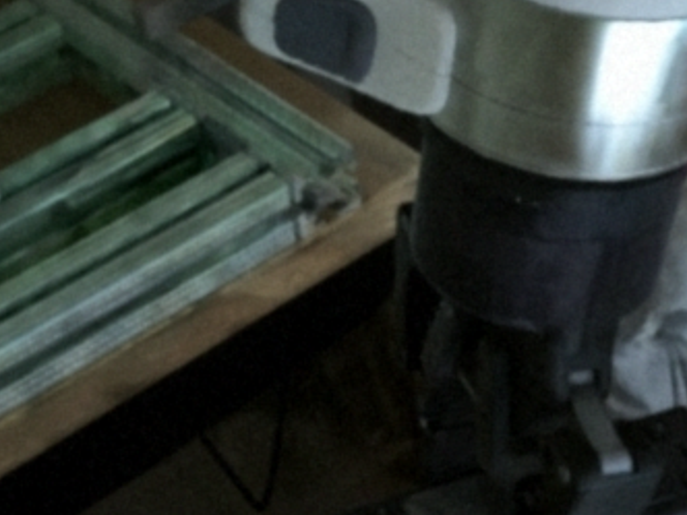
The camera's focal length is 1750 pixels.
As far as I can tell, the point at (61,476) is 832 millimetres from the camera.
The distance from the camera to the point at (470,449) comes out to 589 millimetres.
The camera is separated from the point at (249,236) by 843 millimetres.
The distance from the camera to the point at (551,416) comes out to 499 millimetres.
